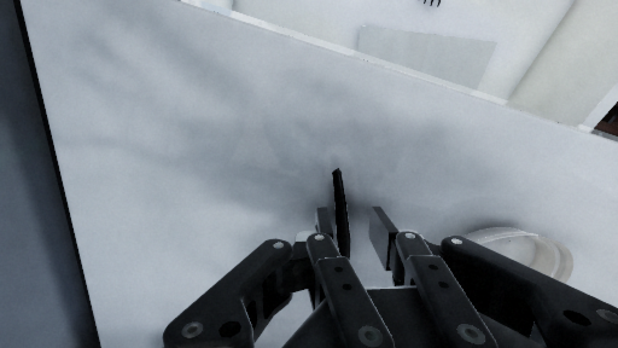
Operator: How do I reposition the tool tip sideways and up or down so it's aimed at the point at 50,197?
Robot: Left: 0.187 m; up: 0.014 m
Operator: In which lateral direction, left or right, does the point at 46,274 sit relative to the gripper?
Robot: Left
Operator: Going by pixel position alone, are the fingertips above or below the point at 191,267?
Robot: Above
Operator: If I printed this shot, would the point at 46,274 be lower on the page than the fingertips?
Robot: Yes
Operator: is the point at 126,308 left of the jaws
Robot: Yes
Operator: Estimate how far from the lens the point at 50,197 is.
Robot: About 0.168 m
